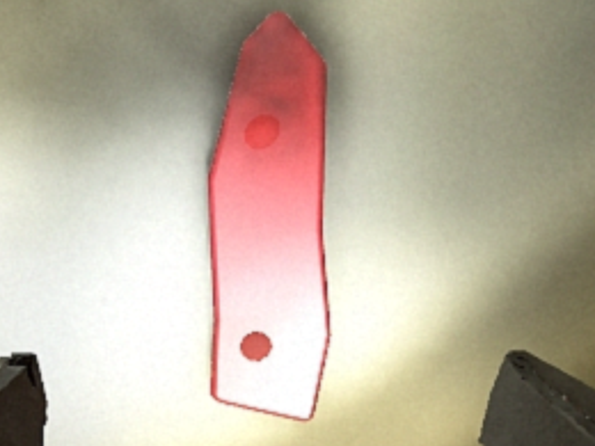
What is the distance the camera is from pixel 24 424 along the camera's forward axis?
74 mm

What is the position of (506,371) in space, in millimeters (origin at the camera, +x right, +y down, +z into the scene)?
(25, 18, 77)

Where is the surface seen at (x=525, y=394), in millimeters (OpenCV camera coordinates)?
(26, 19, 71)

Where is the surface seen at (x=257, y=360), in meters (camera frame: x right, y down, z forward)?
(-0.010, 0.033, 0.161)

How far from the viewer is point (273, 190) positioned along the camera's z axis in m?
0.154

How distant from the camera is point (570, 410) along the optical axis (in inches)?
2.41

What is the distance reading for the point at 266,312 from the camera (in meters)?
0.159

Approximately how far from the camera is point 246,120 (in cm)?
15.0

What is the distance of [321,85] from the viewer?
0.150 metres

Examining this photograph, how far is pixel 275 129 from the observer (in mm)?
151

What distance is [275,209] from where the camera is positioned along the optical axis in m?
0.155

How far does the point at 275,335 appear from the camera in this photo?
16.1 cm
